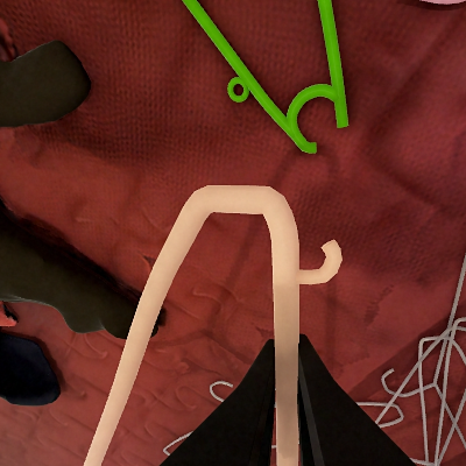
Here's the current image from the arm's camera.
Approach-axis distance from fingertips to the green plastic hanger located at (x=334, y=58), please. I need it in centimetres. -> 11.9 cm in the pointing direction.
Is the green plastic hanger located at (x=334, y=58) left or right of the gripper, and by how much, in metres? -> Best guess: 0.027 m to the right.
